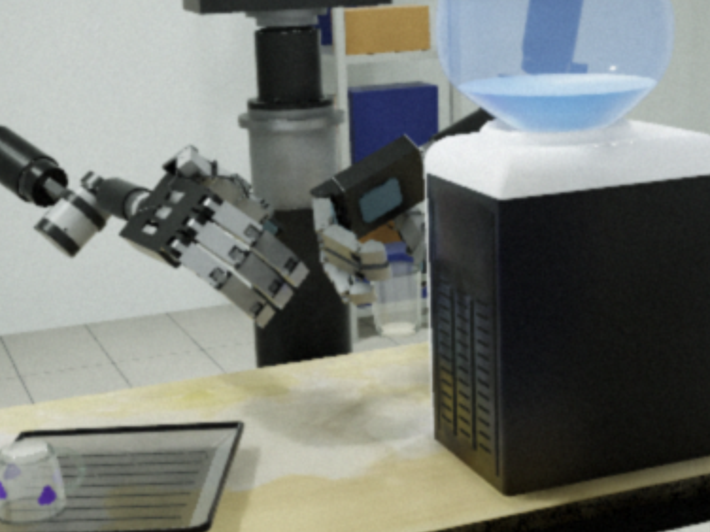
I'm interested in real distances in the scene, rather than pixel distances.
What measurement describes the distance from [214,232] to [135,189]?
203 millimetres

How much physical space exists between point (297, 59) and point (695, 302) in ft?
2.584

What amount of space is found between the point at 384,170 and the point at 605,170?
1.416 ft

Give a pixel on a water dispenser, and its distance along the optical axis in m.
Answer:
[525, 380], 1.447 m

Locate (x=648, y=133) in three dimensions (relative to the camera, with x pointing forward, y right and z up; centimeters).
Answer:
(152.2, 32.7, 14.8)

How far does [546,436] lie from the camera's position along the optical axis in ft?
4.828

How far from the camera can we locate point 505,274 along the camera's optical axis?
141.2cm

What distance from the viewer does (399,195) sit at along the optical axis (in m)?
1.841

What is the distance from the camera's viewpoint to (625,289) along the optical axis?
1.469 m

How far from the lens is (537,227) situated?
1.413m

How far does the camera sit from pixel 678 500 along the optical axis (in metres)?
1.532

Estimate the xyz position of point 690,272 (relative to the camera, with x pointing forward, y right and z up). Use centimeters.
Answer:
(149.5, 36.7, -0.7)

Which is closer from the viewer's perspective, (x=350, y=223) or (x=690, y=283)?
(x=690, y=283)

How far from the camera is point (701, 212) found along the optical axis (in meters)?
1.484

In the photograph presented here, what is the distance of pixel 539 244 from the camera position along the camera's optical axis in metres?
1.418

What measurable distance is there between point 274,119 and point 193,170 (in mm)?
359

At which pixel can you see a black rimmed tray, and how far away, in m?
(119, 485), 1.529 m

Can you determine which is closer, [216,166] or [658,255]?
[658,255]

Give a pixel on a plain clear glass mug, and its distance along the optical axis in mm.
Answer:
(389, 321), 1786 mm

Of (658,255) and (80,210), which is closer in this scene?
(658,255)
